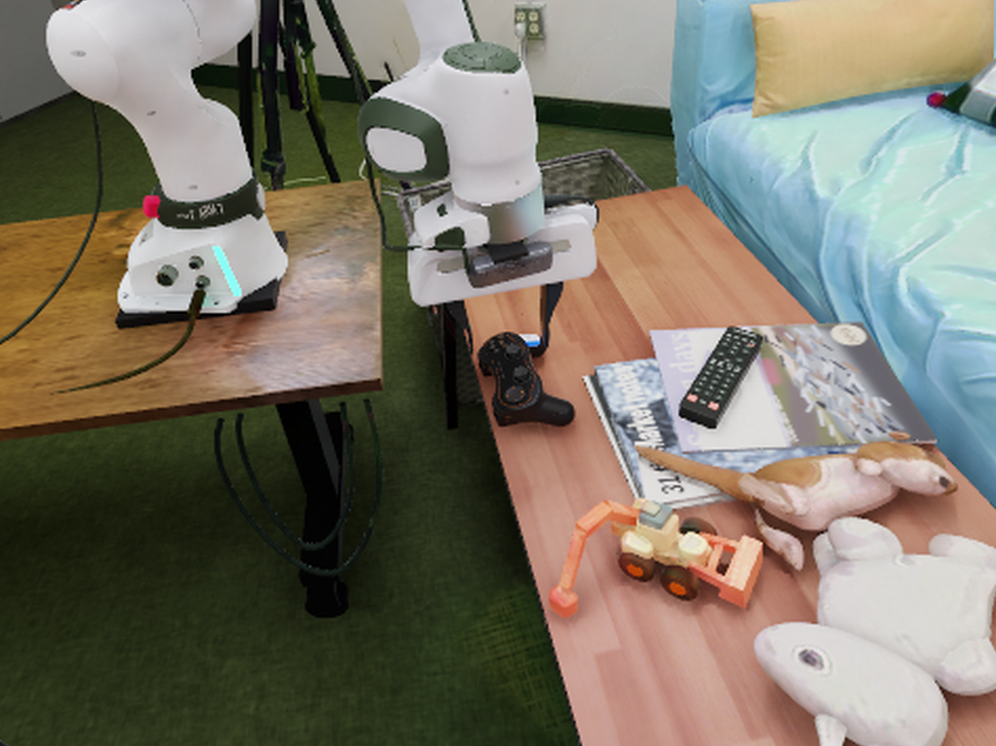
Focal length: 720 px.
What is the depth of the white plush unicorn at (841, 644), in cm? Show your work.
Actual span ≈ 18.5 cm
Endpoints: (754, 641), (993, 651)
Span in the image = √((993 − 754)² + (651 − 641)²) = 239 px
Depth = focal length × actual span / span in the image = 720 × 18.5 / 239 = 55.7 cm
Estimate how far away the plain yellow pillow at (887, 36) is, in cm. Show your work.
Actual span ≈ 49.6 cm
Endpoints: (756, 59), (993, 18)
Span in the image = √((993 − 756)² + (59 − 18)²) = 241 px
Depth = focal length × actual span / span in the image = 720 × 49.6 / 241 = 148.2 cm
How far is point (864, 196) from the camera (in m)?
1.22
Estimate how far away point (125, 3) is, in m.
0.72
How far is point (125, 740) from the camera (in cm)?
104.8
